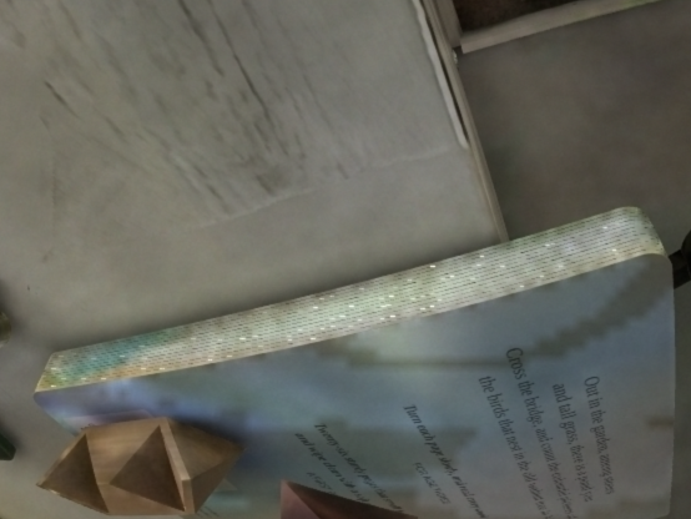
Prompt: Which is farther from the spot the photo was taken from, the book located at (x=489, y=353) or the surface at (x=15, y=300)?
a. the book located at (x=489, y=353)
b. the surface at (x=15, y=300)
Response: b.

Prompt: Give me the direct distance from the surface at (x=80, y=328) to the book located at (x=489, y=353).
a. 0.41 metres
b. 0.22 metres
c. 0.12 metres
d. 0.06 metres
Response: c.

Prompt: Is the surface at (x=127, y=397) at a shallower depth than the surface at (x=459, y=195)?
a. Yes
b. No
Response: b.

